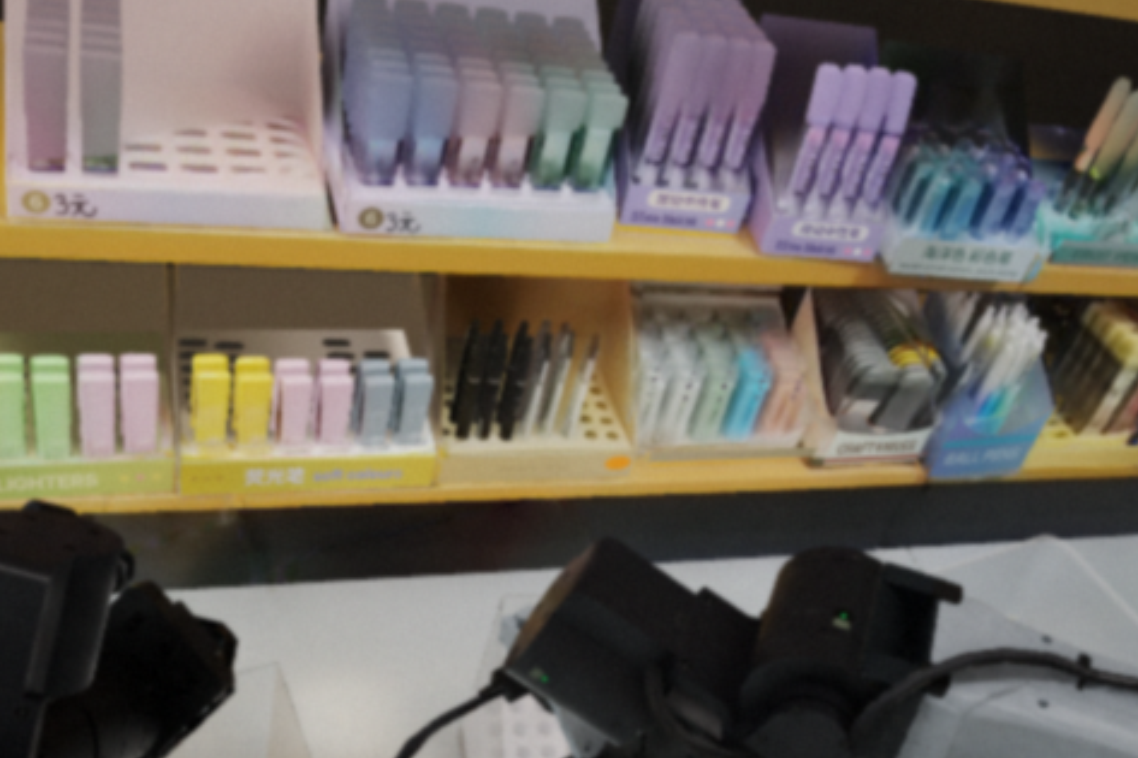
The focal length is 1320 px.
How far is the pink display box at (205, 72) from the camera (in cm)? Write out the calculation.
Real size ~ 19.3 cm
Endpoints: (4, 64), (319, 77)
Size in the image = sqrt((319 - 4)**2 + (77 - 64)**2) = 315 px
Distance = focal length * real size / size in the image = 1320 * 19.3 / 315 = 80.9 cm
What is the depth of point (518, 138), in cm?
82.9
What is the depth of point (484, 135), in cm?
82.1
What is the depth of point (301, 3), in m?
0.859
